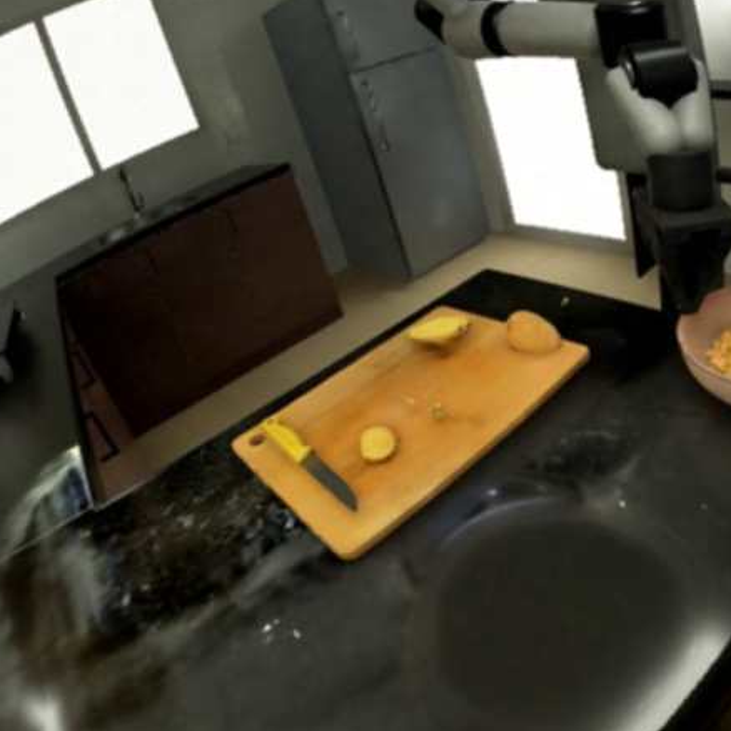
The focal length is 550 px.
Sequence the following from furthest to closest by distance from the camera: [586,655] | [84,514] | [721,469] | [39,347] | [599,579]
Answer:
1. [39,347]
2. [84,514]
3. [721,469]
4. [599,579]
5. [586,655]

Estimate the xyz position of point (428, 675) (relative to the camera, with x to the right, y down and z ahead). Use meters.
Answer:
(0.042, 0.202, 0.323)

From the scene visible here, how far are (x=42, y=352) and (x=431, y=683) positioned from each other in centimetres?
120.9

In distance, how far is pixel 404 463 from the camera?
49.4cm

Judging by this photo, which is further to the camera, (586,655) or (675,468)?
(675,468)

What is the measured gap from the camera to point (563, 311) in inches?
25.31

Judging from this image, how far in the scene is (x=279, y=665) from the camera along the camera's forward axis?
1.176 feet

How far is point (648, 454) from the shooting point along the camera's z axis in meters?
0.416

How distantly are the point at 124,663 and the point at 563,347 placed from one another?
1.700ft

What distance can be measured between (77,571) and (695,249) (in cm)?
64.4

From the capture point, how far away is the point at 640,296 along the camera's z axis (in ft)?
7.068

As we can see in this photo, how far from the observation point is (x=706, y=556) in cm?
31.9

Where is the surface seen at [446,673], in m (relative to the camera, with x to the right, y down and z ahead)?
(0.053, 0.200, 0.320)

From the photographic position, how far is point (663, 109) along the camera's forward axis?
342mm

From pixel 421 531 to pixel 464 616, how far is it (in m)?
0.092

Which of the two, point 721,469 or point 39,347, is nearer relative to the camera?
point 721,469

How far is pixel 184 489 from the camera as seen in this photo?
1.874 ft

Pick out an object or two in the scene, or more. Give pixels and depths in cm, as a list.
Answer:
- knife (306,458): 53.2 cm
- wooden cutting board (424,459): 48.9 cm
- light brown whole potato (541,336): 56.0 cm
